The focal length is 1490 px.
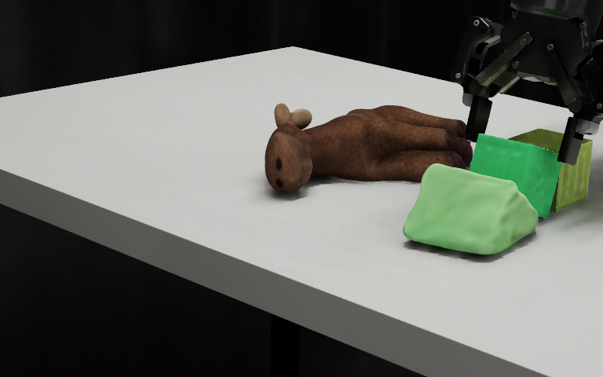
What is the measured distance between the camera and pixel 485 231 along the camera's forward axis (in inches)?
44.68

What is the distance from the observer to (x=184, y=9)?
2034mm

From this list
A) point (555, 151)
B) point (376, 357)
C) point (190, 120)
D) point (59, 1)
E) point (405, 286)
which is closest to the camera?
point (405, 286)

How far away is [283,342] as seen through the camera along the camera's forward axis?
1908mm

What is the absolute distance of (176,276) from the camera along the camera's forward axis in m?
2.14

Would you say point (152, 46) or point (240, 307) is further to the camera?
point (240, 307)

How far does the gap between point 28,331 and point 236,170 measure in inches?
28.39

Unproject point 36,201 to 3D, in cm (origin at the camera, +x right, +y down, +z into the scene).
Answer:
(-23.3, 1.1, 130.9)

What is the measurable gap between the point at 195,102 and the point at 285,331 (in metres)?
0.42

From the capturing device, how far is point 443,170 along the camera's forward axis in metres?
1.18

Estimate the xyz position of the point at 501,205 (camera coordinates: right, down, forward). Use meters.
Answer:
(0.154, 0.013, 1.144)

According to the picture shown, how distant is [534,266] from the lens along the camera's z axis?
3.702 feet

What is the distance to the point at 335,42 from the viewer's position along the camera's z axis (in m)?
2.24

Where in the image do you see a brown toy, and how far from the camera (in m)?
(349,146), 1.319 m

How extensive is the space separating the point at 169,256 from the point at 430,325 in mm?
265

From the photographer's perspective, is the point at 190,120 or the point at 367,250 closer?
the point at 367,250

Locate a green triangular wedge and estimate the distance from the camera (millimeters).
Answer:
(443, 200), 1160 millimeters

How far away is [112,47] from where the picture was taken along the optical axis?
1.93 m

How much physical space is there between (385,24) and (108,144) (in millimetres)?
973
